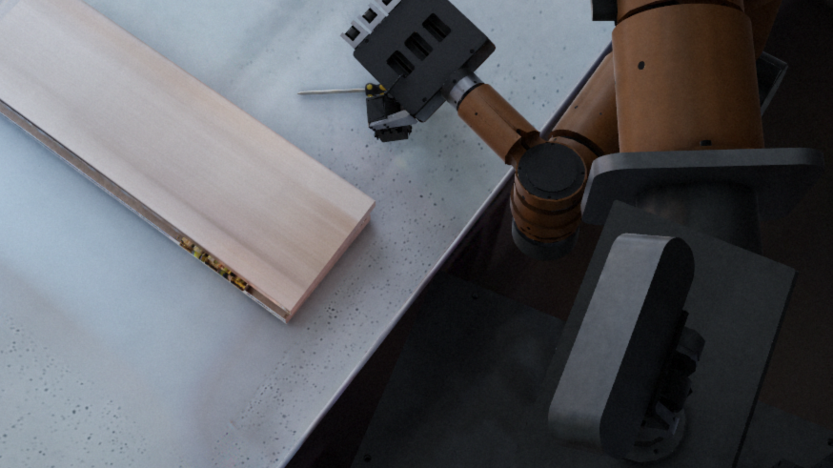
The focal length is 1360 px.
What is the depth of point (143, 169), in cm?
166.3
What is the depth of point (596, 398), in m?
0.884
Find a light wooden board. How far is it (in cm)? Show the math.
Location: (303, 206)
Edges: (120, 201), (205, 84)
Size in the image = sqrt((205 - 120)^2 + (201 - 84)^2) = 145 px
True size ≈ 18.0 cm
Distance = focal length * true size / size in the image = 1360 * 18.0 / 145 = 168.8 cm
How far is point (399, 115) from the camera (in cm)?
155.5
